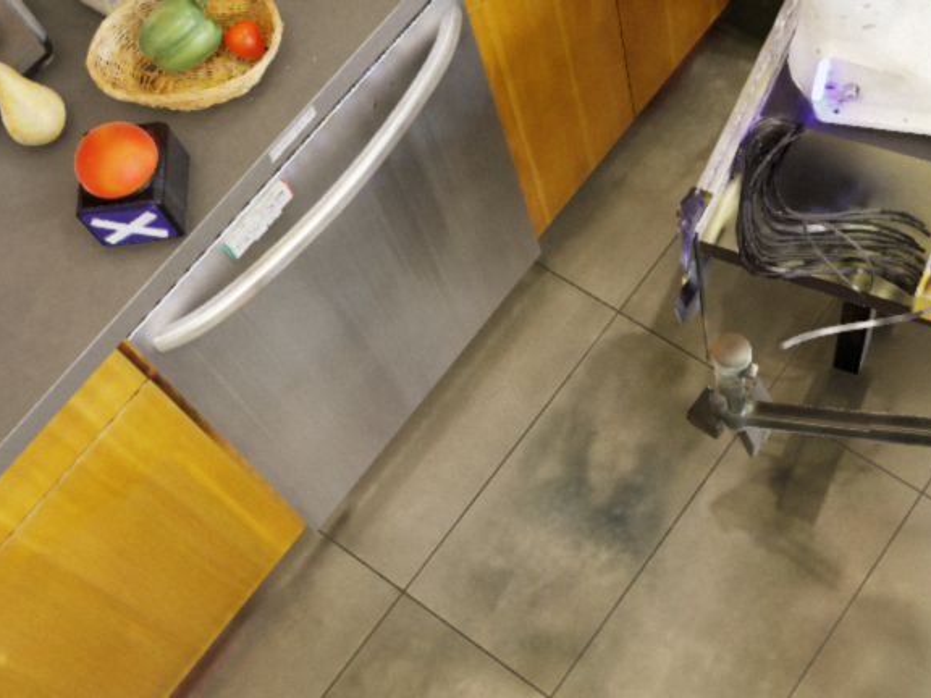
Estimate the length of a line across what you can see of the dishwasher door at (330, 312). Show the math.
Real span ≈ 59.2 cm
Endpoints: (218, 437), (501, 122)
Span in the image = √((501 − 218)² + (437 − 122)²) = 423 px
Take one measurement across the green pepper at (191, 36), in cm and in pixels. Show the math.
Real span ≈ 9.0 cm
Endpoints: (139, 36), (221, 36)
Span in the image = 221 − 139 = 82 px
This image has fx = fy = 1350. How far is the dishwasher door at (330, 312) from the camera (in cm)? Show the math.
Depth = focal length × real span ÷ span in the image = 1350 × 59.2 ÷ 423 = 188.9 cm
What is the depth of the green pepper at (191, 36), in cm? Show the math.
Depth = focal length × real span ÷ span in the image = 1350 × 9.0 ÷ 82 = 148.2 cm
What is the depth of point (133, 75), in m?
1.594
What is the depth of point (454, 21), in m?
1.674
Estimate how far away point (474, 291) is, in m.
2.138
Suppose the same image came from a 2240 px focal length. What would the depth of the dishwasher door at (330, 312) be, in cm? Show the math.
Depth = focal length × real span ÷ span in the image = 2240 × 59.2 ÷ 423 = 313.5 cm
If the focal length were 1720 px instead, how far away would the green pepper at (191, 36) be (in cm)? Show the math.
Depth = focal length × real span ÷ span in the image = 1720 × 9.0 ÷ 82 = 188.8 cm
